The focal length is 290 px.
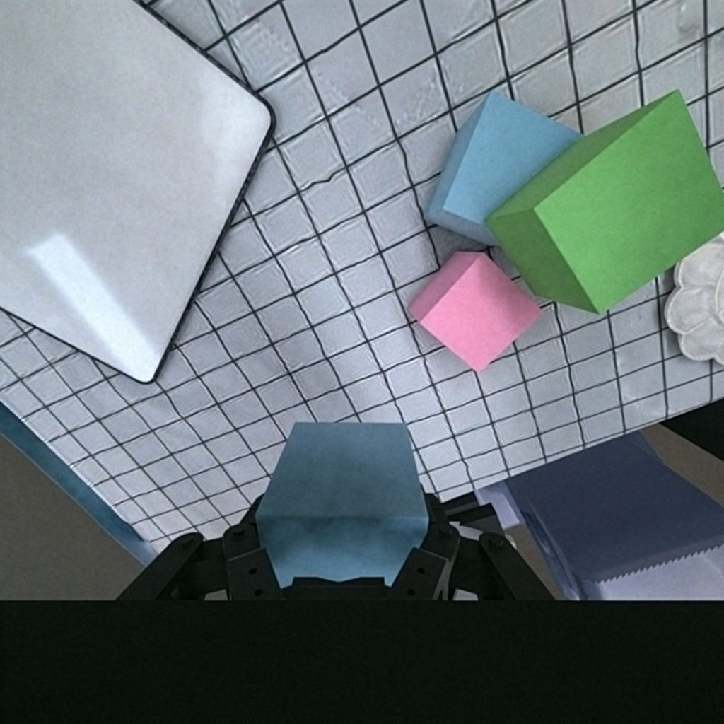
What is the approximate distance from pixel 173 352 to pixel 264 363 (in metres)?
0.099

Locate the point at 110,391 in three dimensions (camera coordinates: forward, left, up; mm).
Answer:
(333, 286, -33)

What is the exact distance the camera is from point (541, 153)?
19.2cm

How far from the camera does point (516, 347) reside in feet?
1.029

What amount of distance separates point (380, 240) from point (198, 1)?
0.702 ft

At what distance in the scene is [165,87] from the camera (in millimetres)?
231

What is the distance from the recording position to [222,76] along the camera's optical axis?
228 mm

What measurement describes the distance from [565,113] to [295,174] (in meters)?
0.230

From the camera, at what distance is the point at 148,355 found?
31.3 centimetres

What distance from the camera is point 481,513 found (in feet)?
1.276

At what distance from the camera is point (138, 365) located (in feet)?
1.039

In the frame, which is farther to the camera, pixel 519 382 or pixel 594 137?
pixel 519 382

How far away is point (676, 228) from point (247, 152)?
0.293 meters

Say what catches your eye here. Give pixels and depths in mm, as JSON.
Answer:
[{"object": "blue cube", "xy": [476, 172], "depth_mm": 196}, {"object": "table", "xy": [106, 515], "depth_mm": 406}, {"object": "pink cube", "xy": [493, 308], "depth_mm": 229}, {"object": "green block", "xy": [585, 261], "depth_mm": 151}]

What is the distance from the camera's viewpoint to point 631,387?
33.0cm

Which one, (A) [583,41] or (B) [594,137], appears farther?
(A) [583,41]

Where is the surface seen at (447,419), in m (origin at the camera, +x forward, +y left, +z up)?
(0.346, -0.101, -0.068)

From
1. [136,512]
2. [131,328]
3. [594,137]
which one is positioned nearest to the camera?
[594,137]
